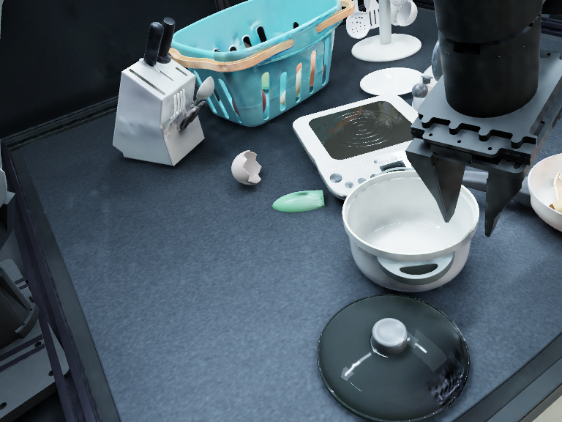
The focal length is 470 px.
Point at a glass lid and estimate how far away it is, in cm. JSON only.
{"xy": [373, 368], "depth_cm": 34.8}
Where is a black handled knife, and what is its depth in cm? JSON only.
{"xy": [154, 34], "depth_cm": 56.4}
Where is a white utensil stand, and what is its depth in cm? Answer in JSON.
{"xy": [382, 50], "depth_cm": 83.3}
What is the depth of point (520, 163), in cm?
29.1
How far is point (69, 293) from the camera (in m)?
0.49
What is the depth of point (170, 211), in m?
0.57
